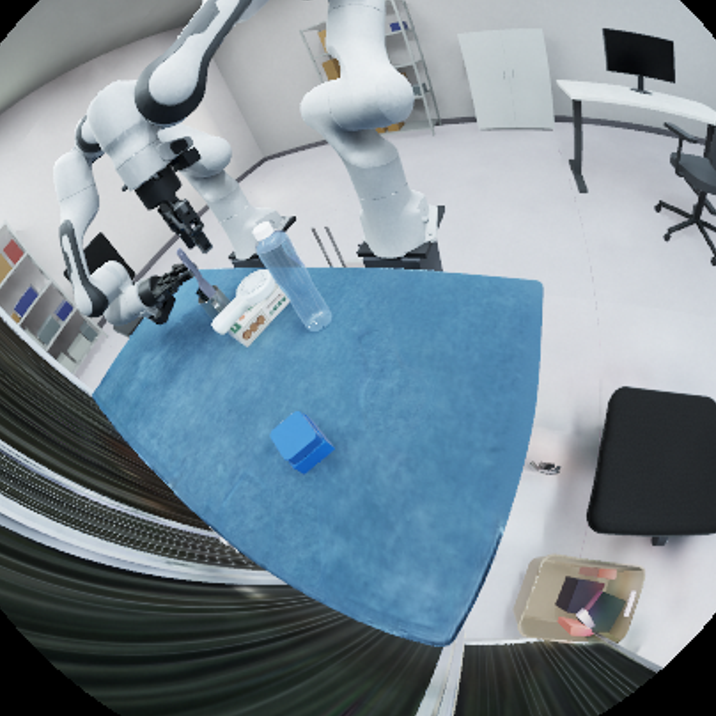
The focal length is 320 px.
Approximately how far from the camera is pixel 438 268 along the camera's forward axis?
0.776 metres

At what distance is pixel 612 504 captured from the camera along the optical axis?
438 mm

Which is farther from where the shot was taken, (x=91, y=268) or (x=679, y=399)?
(x=91, y=268)

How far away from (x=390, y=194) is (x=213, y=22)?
1.468ft

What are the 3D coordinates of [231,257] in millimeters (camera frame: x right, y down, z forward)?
(-420, -322, 942)

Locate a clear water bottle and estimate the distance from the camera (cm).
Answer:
(305, 298), 55.0 cm

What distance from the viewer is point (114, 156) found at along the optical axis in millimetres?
302

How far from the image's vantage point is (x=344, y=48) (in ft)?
1.114

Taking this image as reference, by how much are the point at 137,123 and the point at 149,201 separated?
131 mm

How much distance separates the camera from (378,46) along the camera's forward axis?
0.344m

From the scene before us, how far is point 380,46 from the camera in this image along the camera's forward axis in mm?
347

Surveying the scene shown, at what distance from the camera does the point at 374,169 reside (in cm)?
50.7

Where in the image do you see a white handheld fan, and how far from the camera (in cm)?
(236,309), 63.3 cm

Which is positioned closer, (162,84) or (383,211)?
(162,84)

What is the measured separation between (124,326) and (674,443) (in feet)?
8.094

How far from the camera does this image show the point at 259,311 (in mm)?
647

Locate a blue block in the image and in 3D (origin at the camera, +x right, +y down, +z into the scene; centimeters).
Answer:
[296, 438], at (-8.5, 11.3, 42.5)

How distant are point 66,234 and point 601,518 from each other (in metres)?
1.291

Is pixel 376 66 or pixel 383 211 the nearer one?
pixel 376 66

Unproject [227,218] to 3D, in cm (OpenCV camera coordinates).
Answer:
(-38.0, -39.5, 79.4)
